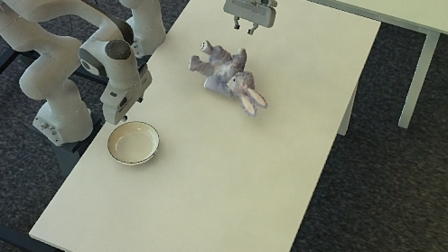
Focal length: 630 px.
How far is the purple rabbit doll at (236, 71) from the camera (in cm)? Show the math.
Real size ≈ 18.0 cm
Opposite edges: (221, 94), (247, 56)
Apparent size = √((247 - 221)² + (94 - 56)²) = 46 px
Depth = focal length × real size / apparent size = 630 × 18.0 / 46 = 246.5 cm
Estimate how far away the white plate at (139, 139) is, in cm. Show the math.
Real size ≈ 17.6 cm
Opposite edges: (116, 160), (151, 125)
Apparent size = √((151 - 116)² + (160 - 125)²) = 49 px
Depth = focal length × real size / apparent size = 630 × 17.6 / 49 = 226.3 cm
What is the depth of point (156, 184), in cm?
217.0
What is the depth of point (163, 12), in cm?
376.7
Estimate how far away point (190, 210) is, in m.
2.112
